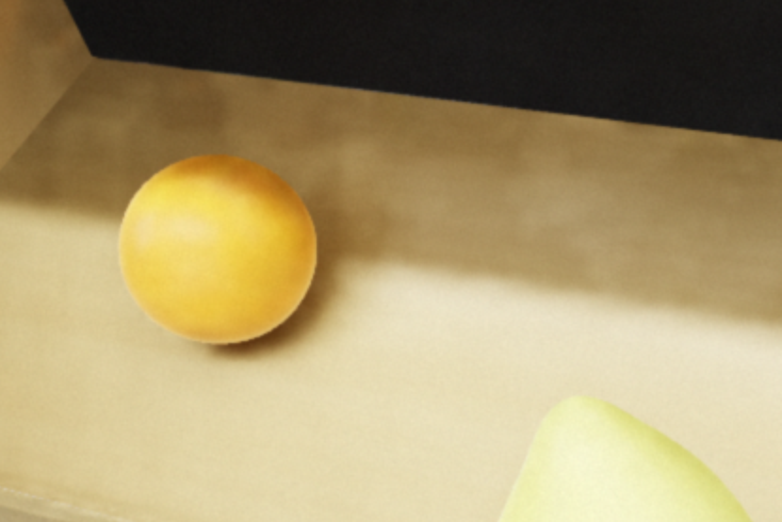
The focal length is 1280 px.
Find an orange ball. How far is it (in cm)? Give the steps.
Pixel: (255, 251)
Edges: (119, 248), (316, 248)
Size in pixels = 316 − 119 = 197 px
Real size ≈ 4.0 cm
Depth = focal length × real size / size in pixels = 1280 × 4.0 / 197 = 26.0 cm
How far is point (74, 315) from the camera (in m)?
0.304
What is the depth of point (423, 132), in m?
0.328
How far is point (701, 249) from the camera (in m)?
0.287
